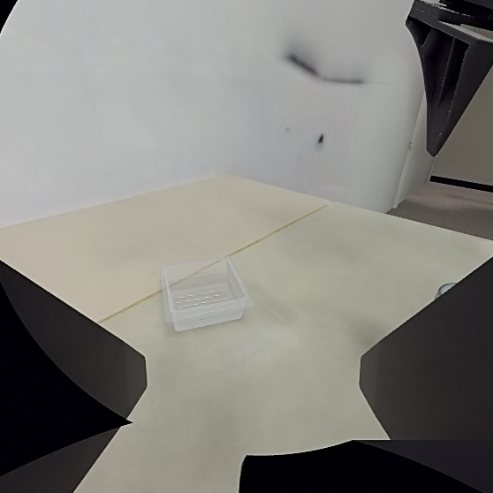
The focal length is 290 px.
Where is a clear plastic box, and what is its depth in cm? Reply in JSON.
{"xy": [209, 294], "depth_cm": 40.5}
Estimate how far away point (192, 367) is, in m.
0.301
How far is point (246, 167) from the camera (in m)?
1.093
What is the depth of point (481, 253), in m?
0.546
